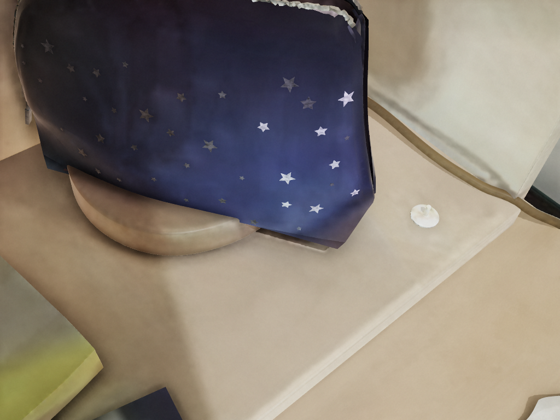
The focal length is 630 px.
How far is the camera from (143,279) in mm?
341

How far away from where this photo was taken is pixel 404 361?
341 mm

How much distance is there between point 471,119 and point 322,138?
0.141 meters

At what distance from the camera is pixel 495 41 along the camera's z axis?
0.354 m

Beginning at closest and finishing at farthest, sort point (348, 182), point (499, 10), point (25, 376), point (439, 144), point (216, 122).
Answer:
point (25, 376) < point (216, 122) < point (348, 182) < point (499, 10) < point (439, 144)

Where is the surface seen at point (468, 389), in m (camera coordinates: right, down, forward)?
(0.100, 0.095, 0.334)

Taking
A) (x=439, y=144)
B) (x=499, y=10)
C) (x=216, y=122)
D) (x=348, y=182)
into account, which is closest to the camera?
(x=216, y=122)

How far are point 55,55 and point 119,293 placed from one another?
4.89 inches

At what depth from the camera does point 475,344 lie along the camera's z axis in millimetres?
352

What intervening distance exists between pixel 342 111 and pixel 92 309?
163 millimetres

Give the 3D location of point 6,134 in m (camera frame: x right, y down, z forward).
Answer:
(-0.162, -0.045, 0.376)

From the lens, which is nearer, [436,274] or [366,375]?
[366,375]

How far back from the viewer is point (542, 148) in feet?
1.196

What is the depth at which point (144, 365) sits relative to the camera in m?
0.310

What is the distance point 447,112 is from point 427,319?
0.443 feet

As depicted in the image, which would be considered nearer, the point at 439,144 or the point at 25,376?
the point at 25,376

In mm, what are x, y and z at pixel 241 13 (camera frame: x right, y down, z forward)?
(-16, -82, 266)

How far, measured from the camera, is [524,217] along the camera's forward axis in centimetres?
41.6

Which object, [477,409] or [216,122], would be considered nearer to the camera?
[216,122]

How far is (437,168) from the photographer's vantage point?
16.38 inches

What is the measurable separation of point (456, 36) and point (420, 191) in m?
0.095

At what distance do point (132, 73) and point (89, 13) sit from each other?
0.102ft

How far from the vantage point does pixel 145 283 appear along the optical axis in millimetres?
340
